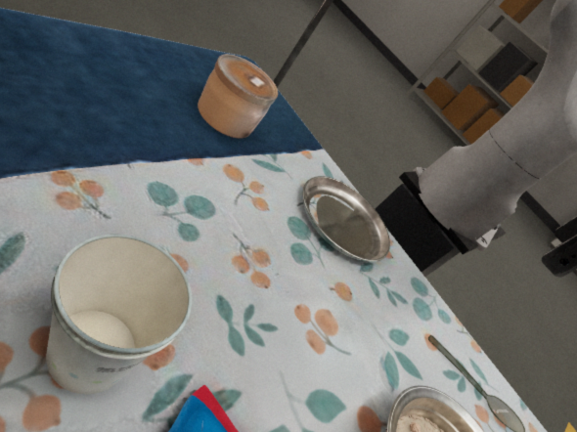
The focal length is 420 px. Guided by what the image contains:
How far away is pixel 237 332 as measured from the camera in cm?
34.3

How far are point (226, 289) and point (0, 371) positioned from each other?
17.7 cm

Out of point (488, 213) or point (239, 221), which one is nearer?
point (239, 221)

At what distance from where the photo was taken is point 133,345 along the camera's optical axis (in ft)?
0.900

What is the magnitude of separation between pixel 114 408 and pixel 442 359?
1.200 ft

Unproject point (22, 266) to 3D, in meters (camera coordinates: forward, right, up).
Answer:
(0.277, -0.184, -0.035)

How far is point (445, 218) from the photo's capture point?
0.700 metres

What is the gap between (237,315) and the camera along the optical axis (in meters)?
0.355

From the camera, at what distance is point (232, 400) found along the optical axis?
11.92 inches

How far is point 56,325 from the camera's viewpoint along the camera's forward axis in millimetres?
207

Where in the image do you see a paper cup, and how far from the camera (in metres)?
(141,285), 0.261 metres

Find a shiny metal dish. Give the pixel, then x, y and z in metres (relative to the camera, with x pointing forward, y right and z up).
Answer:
[351, 237], at (0.535, 0.080, -0.029)

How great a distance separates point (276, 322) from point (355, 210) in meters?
0.257

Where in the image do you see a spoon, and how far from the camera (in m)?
[512,423], 0.465 m

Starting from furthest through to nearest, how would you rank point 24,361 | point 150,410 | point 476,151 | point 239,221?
point 476,151 > point 239,221 > point 150,410 > point 24,361

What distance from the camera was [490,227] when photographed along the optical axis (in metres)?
0.701

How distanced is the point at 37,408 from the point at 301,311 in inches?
9.22

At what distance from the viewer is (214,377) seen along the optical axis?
306 mm

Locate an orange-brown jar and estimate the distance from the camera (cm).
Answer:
(238, 112), 50.0 cm

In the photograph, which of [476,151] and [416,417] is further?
[476,151]

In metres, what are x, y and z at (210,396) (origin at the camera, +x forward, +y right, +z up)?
(0.284, -0.055, -0.127)
